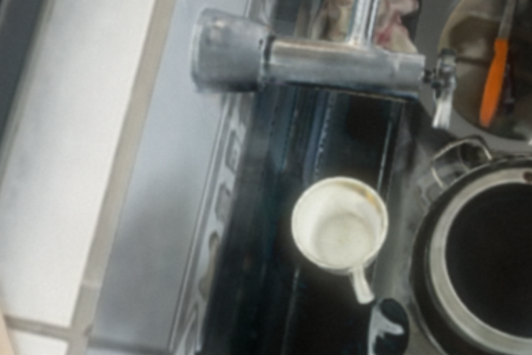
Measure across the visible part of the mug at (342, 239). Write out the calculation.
Real size ≈ 7.1 cm
Endpoints: (320, 266), (379, 196)
Size in pixels = √((379 − 320)² + (266 − 196)²) = 92 px
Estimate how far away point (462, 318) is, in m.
0.629
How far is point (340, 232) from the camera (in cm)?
62.0
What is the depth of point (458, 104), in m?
0.787
